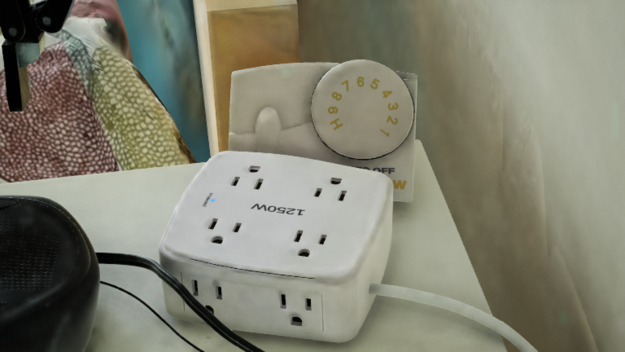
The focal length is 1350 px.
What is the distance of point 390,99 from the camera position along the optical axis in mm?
741

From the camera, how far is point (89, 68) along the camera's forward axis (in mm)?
929

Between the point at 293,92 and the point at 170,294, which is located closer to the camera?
the point at 170,294

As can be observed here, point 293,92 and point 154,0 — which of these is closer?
point 293,92

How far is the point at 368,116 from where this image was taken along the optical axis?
74.3 cm

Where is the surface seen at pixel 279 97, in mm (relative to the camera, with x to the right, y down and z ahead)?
(-18, -44, 755)

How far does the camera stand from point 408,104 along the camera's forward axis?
2.431 feet

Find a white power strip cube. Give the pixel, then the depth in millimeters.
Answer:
[302,244], 667 millimeters

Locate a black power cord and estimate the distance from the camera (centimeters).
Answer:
(207, 317), 62.9 centimeters

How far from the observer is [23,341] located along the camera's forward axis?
612mm

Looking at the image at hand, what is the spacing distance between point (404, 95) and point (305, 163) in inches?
2.67

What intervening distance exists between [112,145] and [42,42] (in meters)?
0.213

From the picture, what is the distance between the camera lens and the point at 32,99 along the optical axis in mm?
922

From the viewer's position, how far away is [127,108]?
91.8cm

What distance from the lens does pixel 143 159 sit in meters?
0.909

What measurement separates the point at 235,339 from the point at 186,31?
49.0 centimetres

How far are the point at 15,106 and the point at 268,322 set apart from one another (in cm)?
17.9

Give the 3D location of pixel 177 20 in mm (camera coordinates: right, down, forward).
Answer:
(-107, -123, 1070)

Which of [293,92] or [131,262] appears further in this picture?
[293,92]
